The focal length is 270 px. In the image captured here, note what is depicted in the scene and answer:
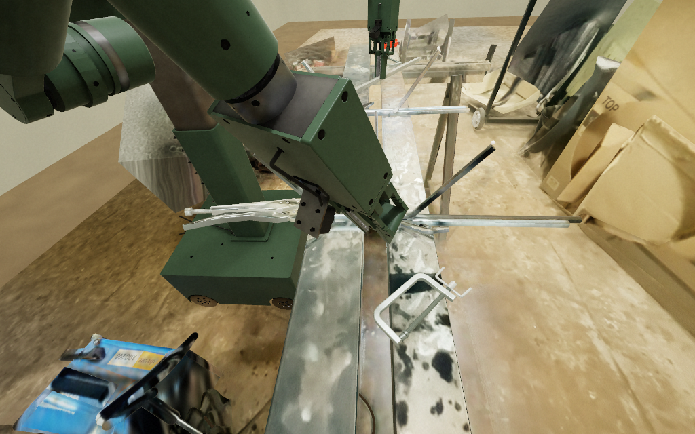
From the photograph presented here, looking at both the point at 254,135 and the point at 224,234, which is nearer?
the point at 254,135

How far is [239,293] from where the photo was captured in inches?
47.74

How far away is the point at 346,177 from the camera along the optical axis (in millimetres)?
159

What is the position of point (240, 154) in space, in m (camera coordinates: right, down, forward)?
(-0.400, -0.232, 1.001)

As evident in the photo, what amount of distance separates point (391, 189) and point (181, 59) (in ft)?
0.52

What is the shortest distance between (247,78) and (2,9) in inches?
5.75

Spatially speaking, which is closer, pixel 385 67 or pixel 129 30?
pixel 129 30

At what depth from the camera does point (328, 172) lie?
15.0cm

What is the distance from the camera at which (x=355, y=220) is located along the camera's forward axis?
1.030ft

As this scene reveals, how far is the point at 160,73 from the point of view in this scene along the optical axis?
2.381ft

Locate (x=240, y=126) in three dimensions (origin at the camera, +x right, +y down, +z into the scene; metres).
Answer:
(-0.063, -0.053, 0.157)

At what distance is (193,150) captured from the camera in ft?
2.93

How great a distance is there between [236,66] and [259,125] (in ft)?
0.11

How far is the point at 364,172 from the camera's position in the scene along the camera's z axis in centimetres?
17.3

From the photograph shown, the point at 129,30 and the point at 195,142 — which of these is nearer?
the point at 129,30

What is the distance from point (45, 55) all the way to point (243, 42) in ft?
0.61

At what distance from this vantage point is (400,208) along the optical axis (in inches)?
10.03
